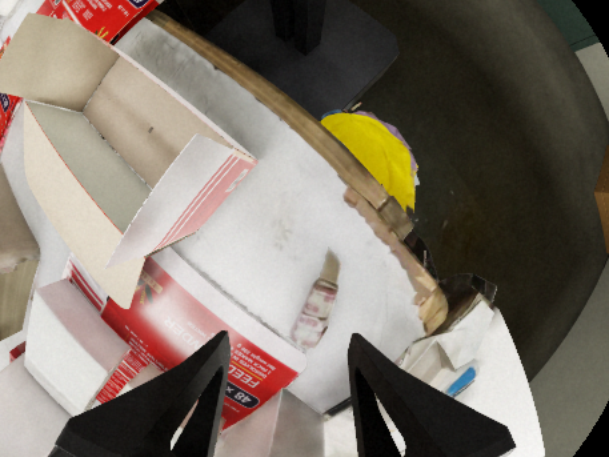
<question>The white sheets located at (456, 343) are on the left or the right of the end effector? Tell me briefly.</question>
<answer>Hmm, right.</answer>
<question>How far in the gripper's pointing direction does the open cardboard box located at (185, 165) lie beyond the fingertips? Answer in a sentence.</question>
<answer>It's 2.4 cm.</answer>
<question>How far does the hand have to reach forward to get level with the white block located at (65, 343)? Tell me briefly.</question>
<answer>Estimated 5.1 cm.</answer>
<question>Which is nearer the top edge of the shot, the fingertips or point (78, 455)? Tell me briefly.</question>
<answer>The fingertips are nearer the top of the shot than point (78, 455).</answer>
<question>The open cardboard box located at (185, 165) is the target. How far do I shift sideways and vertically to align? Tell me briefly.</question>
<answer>4.5 cm left and 7.2 cm up, then it's aligned.</answer>
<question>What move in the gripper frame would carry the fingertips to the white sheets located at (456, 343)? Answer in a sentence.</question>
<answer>In the end effector's own frame, reaching the white sheets located at (456, 343) takes a move of 21.2 cm right, 13.6 cm down and 10.8 cm forward.</answer>
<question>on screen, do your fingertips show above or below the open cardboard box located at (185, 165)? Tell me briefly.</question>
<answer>In the picture, the fingertips are below the open cardboard box located at (185, 165).</answer>
